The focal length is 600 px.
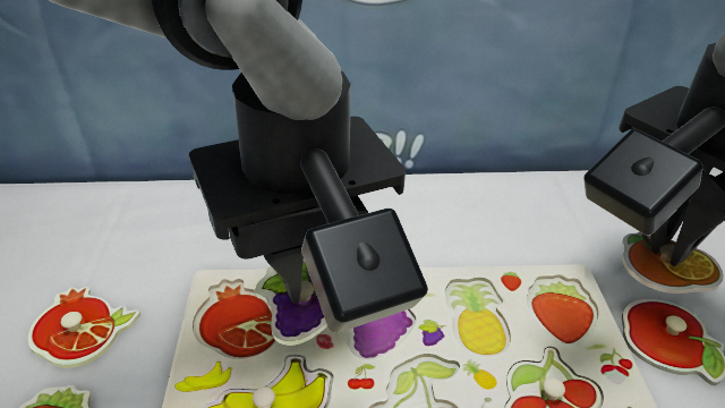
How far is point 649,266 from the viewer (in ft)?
1.353

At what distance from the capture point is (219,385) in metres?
0.363

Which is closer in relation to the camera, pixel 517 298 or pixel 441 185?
pixel 517 298

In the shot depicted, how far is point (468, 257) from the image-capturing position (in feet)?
1.535

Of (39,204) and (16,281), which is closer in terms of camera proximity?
(16,281)

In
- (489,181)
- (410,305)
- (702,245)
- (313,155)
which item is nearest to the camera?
(410,305)

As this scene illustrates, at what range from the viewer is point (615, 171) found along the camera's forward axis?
0.308 m

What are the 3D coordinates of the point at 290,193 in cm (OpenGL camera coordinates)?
(-3.5, 0.5, -29.4)

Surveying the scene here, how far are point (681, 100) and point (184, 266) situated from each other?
1.202 ft

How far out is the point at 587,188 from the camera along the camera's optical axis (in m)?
0.319

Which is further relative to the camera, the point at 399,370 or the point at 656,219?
the point at 399,370

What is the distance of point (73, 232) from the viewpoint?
48.2 cm

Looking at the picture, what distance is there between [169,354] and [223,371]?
0.147 feet

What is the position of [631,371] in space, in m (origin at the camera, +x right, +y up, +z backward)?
(0.171, -0.106, -0.379)

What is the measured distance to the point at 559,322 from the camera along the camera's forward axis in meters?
0.414

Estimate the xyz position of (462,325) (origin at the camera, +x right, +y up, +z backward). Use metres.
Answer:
(0.069, -0.084, -0.410)

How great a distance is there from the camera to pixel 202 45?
0.229m

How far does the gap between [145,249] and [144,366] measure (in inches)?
4.48

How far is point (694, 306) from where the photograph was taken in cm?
43.2

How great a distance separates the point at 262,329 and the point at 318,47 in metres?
0.217

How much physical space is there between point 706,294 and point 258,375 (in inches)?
12.98

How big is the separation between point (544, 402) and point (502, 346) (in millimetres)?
48

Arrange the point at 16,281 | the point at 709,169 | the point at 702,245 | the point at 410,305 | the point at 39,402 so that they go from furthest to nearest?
the point at 702,245 > the point at 16,281 > the point at 709,169 > the point at 39,402 > the point at 410,305
